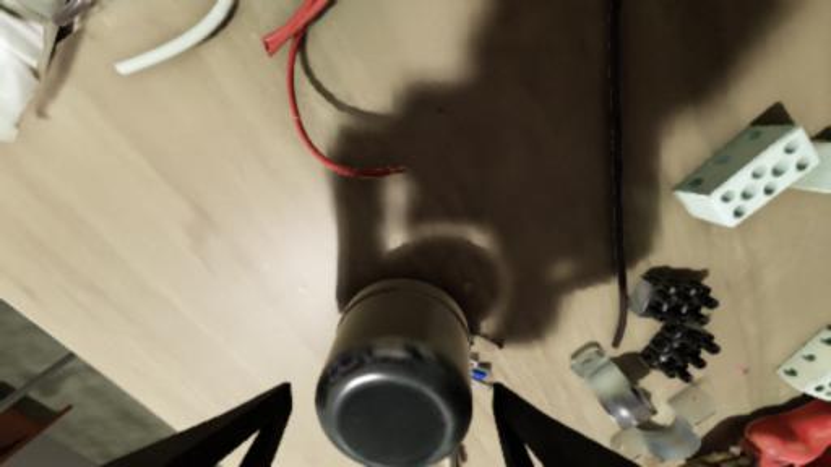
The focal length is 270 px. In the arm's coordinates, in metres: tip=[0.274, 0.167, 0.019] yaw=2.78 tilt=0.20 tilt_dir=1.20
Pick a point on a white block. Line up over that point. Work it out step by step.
White block: pixel (714, 180)
Going straight down, the gripper lands at: (397, 334)
Gap right in the picture ≈ 0.137 m
Gap up in the picture ≈ 0.093 m
Picture right, in the arm's axes = (cos(yaw), sin(yaw)) = (cos(2.78), sin(2.78)) = (-0.935, 0.354)
Picture up, in the arm's axes = (-sin(yaw), cos(yaw)) = (-0.354, -0.935)
Move = gap right · picture right + gap up · picture up = 0.137 · (-0.935, 0.354) + 0.093 · (-0.354, -0.935) = (-0.161, -0.038) m
New position = tip + move = (0.274, 0.167) + (-0.161, -0.038) = (0.113, 0.129) m
Length of the move = √((-0.161)² + (-0.038)²) = 0.165 m
Lined up to begin with (within 0.02 m)? 0.165 ≥ 0.02, so no
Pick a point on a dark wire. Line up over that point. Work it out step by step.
Dark wire: pixel (615, 114)
Going straight down, the gripper lands at: (397, 334)
Gap right in the picture ≈ 0.094 m
Gap up in the picture ≈ 0.119 m
Picture right, in the arm's axes = (cos(yaw), sin(yaw)) = (cos(2.78), sin(2.78)) = (-0.935, 0.354)
Picture up, in the arm's axes = (-sin(yaw), cos(yaw)) = (-0.354, -0.935)
Move = gap right · picture right + gap up · picture up = 0.094 · (-0.935, 0.354) + 0.119 · (-0.354, -0.935) = (-0.130, -0.078) m
New position = tip + move = (0.274, 0.167) + (-0.130, -0.078) = (0.144, 0.089) m
Length of the move = √((-0.130)² + (-0.078)²) = 0.152 m
Lined up to begin with (within 0.02 m)? 0.152 ≥ 0.02, so no
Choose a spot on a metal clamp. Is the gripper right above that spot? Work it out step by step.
Metal clamp: pixel (677, 433)
Going straight down, the gripper lands at: (397, 334)
Gap right in the picture ≈ 0.186 m
Gap up in the picture ≈ -0.076 m
Picture right, in the arm's axes = (cos(yaw), sin(yaw)) = (cos(2.78), sin(2.78)) = (-0.935, 0.354)
Picture up, in the arm's axes = (-sin(yaw), cos(yaw)) = (-0.354, -0.935)
Move = gap right · picture right + gap up · picture up = 0.186 · (-0.935, 0.354) + (-0.076) · (-0.354, -0.935) = (-0.147, 0.137) m
New position = tip + move = (0.274, 0.167) + (-0.147, 0.137) = (0.127, 0.304) m
Length of the move = √((-0.147)² + 0.137²) = 0.201 m
Lined up (within 0.02 m)? 0.201 ≥ 0.02, so no
